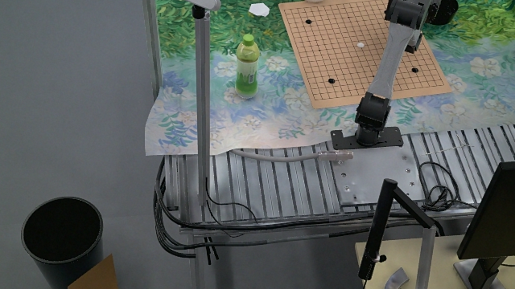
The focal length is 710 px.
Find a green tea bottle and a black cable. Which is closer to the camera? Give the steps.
Green tea bottle: pixel (250, 86), depth ≈ 205.9 cm
Black cable: pixel (323, 237), depth ≈ 181.7 cm
Compare the depths: 181.7 < 205.9
Answer: black cable
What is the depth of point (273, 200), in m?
1.866
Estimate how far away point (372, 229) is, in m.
1.662
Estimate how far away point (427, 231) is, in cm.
162.9
